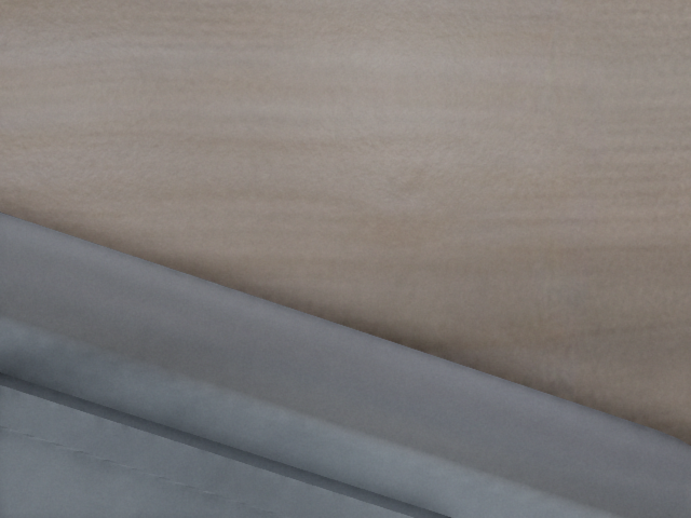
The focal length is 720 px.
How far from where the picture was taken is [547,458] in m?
0.114

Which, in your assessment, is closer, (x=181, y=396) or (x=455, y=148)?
(x=181, y=396)

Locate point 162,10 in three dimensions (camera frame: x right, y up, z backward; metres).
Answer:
(-0.042, 0.057, -0.165)

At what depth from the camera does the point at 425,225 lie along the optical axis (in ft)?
0.555

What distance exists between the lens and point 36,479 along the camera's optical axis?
3.54 inches

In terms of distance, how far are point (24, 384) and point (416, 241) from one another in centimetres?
9.9

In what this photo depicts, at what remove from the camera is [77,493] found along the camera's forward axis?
0.296 feet

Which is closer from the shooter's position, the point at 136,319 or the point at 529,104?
the point at 136,319

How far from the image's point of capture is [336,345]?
5.67 inches

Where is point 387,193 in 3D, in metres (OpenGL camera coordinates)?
(0.010, 0.015, -0.169)

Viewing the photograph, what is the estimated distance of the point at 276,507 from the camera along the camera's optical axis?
0.090 meters

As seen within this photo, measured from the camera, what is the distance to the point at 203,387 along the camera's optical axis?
0.094 metres

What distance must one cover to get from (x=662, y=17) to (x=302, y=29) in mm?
83

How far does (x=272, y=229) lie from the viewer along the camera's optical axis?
168 mm

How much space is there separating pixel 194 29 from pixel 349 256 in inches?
2.47

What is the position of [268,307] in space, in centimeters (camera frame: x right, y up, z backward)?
(-1.7, -1.1, -16.0)

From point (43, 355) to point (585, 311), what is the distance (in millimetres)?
124

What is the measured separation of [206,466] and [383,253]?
88mm

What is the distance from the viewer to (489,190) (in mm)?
169

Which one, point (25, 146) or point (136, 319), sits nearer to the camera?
point (136, 319)

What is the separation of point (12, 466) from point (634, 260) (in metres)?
0.139
